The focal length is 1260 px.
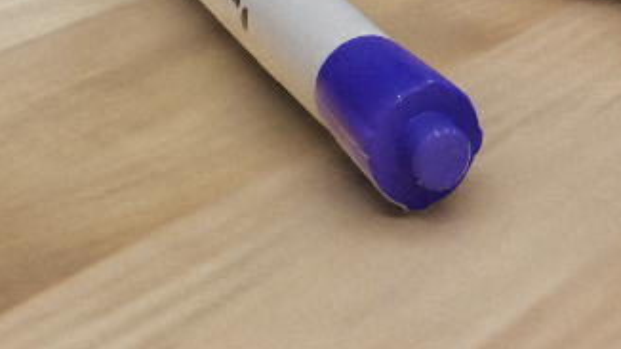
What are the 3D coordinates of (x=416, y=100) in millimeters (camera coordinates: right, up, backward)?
(14, 10, -167)

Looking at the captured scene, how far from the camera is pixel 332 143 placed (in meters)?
0.196

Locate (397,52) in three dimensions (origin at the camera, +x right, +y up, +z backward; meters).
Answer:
(0.012, 0.017, -0.178)

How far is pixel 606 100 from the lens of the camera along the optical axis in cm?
20.4

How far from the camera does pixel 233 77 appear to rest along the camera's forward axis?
0.222 m

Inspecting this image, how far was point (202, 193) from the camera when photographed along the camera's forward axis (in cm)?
18.4

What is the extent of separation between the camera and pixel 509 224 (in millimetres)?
170

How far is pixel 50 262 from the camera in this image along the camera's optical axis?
170 millimetres

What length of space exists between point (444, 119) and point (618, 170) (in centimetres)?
3.1

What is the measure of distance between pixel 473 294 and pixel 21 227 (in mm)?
66

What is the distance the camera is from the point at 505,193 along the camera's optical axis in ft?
0.584

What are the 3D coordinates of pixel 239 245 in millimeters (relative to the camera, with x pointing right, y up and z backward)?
(-10, -10, -170)

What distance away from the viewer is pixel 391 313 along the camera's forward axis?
153mm

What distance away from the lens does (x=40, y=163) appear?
197mm
